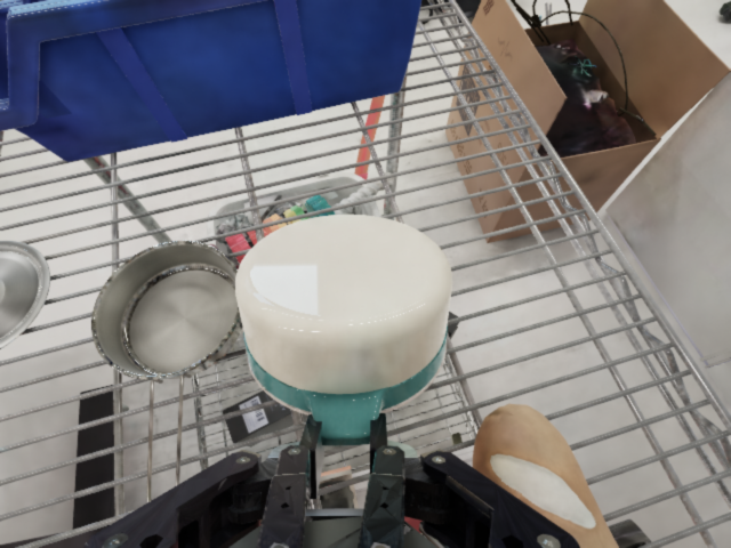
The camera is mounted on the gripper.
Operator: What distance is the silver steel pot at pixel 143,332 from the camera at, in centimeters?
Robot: 29 cm
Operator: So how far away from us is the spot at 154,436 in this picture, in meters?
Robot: 0.26 m
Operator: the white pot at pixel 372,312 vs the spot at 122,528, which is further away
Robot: the white pot at pixel 372,312
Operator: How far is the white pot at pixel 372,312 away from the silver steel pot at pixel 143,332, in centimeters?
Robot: 19 cm
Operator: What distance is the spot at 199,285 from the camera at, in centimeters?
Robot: 31 cm
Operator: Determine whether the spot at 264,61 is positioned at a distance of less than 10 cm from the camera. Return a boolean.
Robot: false
